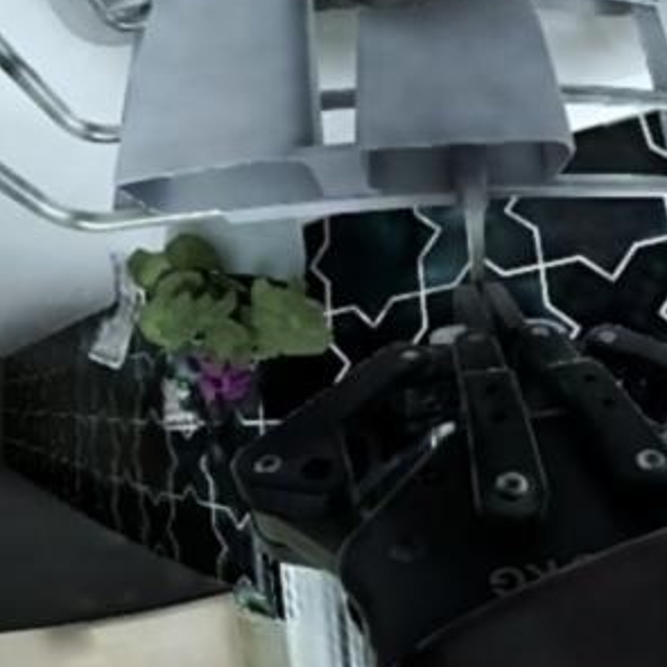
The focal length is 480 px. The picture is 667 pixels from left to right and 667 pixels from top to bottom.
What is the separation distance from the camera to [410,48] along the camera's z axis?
0.130 meters

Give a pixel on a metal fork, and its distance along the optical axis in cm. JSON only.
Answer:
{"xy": [469, 161], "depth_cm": 15.1}

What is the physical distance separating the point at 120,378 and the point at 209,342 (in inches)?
21.85

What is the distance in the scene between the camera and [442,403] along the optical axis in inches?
4.73

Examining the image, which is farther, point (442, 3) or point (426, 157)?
point (426, 157)

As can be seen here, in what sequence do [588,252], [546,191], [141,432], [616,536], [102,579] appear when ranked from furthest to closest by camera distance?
[141,432] → [102,579] → [588,252] → [546,191] → [616,536]

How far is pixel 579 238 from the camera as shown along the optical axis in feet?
1.032

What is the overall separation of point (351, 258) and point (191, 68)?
1.071 ft

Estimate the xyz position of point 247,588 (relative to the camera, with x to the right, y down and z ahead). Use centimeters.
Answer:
(-11.2, 31.0, 51.9)

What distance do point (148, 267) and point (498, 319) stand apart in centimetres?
26.5

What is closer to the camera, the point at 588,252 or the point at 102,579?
the point at 588,252

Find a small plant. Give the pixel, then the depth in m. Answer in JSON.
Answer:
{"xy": [227, 263], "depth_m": 0.341}

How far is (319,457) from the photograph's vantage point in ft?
0.290

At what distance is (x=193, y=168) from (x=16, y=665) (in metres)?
0.501

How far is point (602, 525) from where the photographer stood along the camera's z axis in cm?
6.5

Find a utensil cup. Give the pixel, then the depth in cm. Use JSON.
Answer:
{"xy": [231, 73], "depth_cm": 13.9}

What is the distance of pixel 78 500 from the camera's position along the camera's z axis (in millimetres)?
915

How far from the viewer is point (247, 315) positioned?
0.319m

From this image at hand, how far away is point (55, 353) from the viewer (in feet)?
3.578

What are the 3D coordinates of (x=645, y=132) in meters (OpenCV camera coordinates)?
(0.234, -0.151, 0.281)
